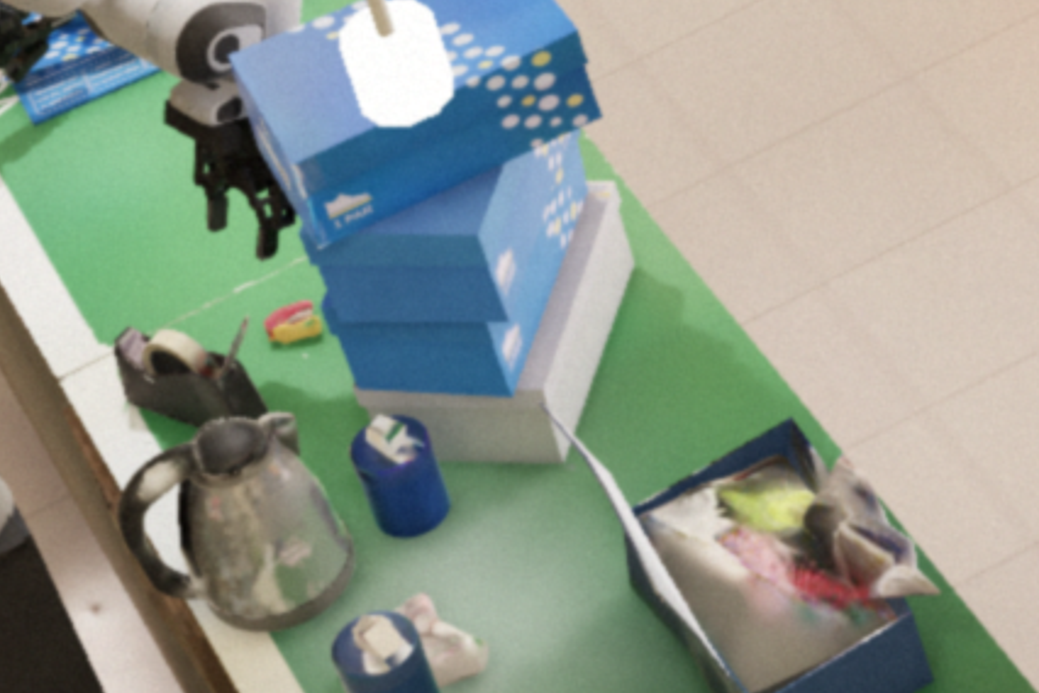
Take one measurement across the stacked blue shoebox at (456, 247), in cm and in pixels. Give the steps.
Actual size ≈ 13.4 cm
Edges: (438, 195), (482, 321)
Apparent size = √((482 − 438)² + (321 − 195)²) = 133 px
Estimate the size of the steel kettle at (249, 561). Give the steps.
Actual size ≈ 21.7 cm
Edges: (190, 442), (282, 629)
Apparent size = √((282 − 190)² + (629 − 442)²) = 208 px
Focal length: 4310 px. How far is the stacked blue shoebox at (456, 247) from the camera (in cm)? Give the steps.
Depth = focal length × actual size / apparent size = 4310 × 13.4 / 133 = 434.2 cm
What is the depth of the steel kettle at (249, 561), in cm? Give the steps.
Depth = focal length × actual size / apparent size = 4310 × 21.7 / 208 = 449.6 cm
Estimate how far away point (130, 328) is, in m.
4.561
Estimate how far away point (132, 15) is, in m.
4.296
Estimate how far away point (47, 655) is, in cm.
445.4
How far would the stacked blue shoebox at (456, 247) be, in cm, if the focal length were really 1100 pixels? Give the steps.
Depth = focal length × actual size / apparent size = 1100 × 13.4 / 133 = 110.8 cm
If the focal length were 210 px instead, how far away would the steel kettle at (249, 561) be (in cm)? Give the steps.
Depth = focal length × actual size / apparent size = 210 × 21.7 / 208 = 21.9 cm
